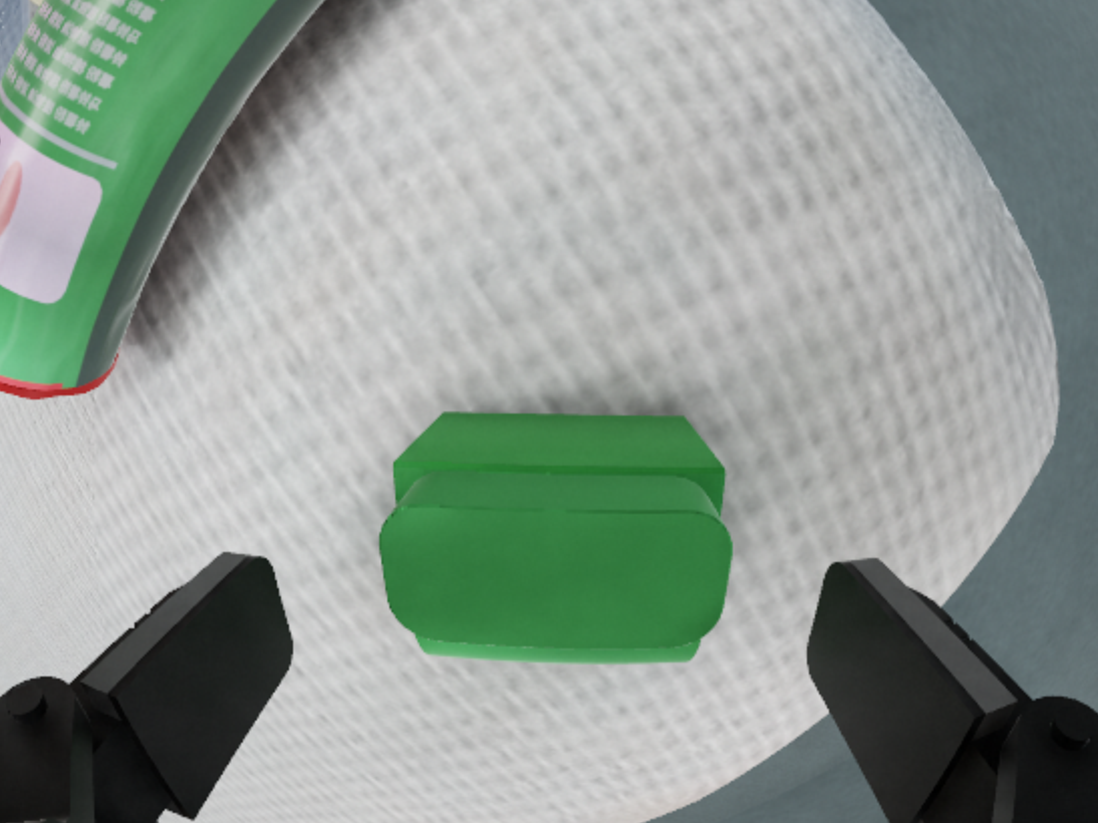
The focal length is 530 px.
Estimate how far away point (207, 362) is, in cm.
12.8
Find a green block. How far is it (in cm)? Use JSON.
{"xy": [651, 540], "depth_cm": 7.8}
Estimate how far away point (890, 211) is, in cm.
11.6
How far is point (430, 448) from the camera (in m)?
0.101
